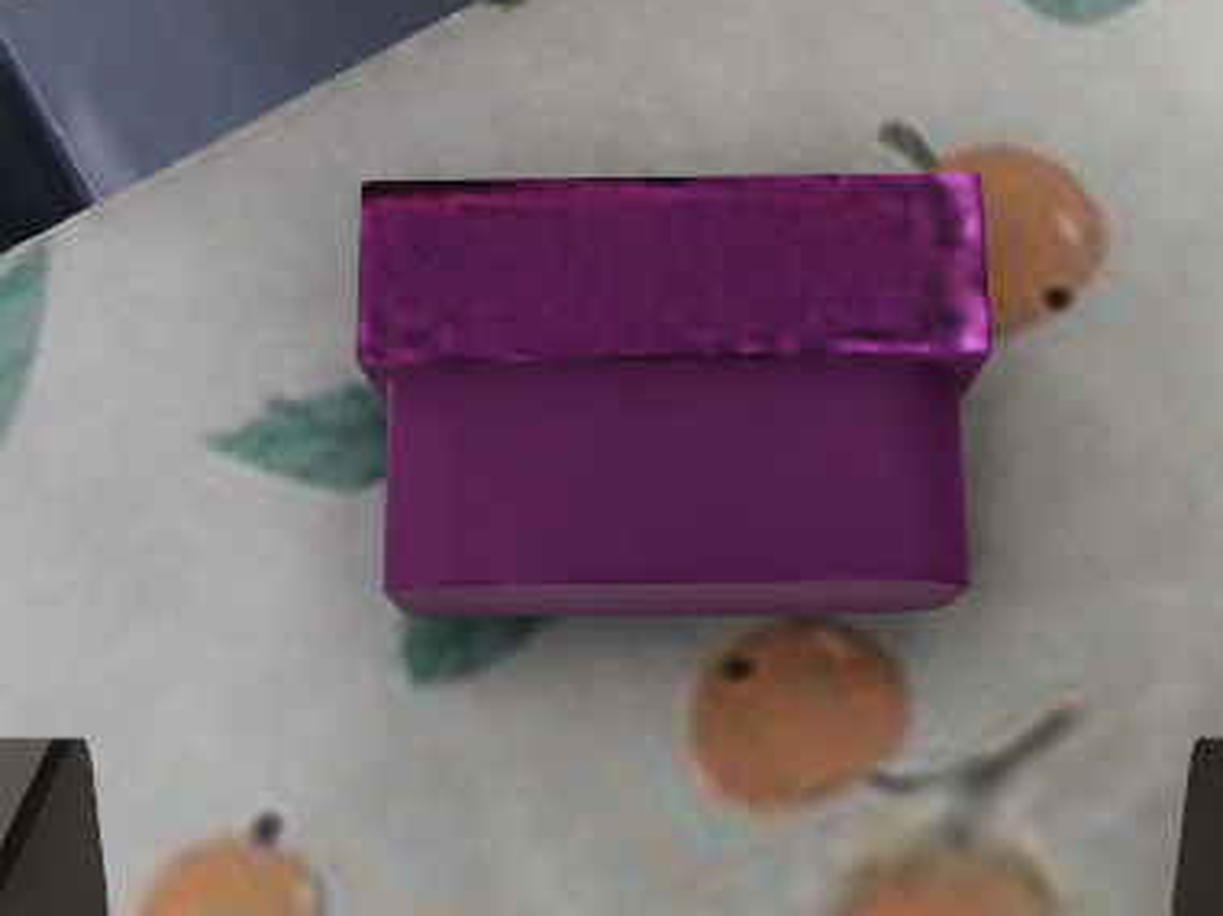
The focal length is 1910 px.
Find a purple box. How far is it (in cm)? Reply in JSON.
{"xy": [724, 482], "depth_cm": 18.8}
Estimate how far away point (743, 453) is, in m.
0.189
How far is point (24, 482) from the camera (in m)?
0.219
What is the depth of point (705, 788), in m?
0.203
